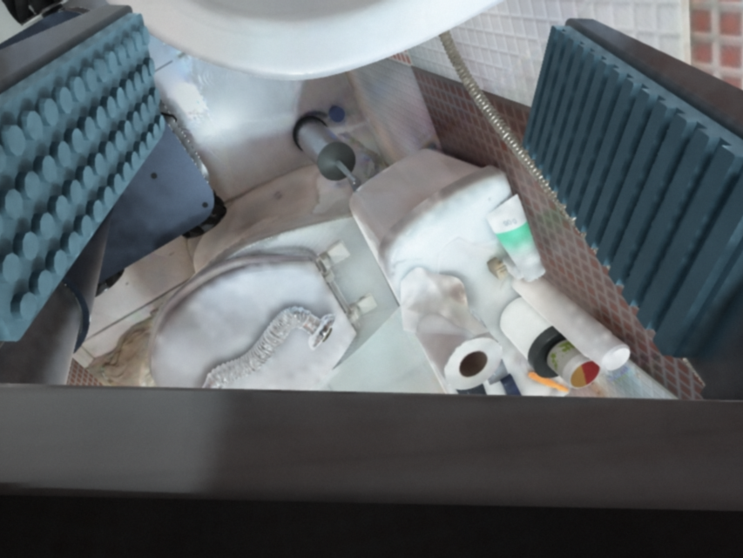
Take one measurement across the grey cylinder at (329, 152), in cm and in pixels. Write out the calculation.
True size ≈ 8.6 cm
Edges: (316, 166), (342, 140)
Size in the image = √((342 − 316)² + (166 − 140)²) = 37 px
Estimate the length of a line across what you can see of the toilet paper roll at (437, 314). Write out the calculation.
True size ≈ 19.4 cm
Edges: (411, 270), (480, 384)
Size in the image = √((480 − 411)² + (384 − 270)²) = 133 px
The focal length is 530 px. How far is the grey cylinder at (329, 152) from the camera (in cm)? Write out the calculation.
Depth = focal length × true size ÷ size in the image = 530 × 8.6 ÷ 37 = 123.2 cm
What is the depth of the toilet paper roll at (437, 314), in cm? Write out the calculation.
Depth = focal length × true size ÷ size in the image = 530 × 19.4 ÷ 133 = 77.3 cm
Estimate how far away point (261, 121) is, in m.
1.394
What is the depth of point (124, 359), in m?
1.596
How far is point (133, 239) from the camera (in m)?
1.171
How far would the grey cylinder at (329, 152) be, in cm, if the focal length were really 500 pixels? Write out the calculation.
Depth = focal length × true size ÷ size in the image = 500 × 8.6 ÷ 37 = 116.2 cm
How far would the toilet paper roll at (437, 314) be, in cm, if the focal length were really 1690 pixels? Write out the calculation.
Depth = focal length × true size ÷ size in the image = 1690 × 19.4 ÷ 133 = 246.5 cm
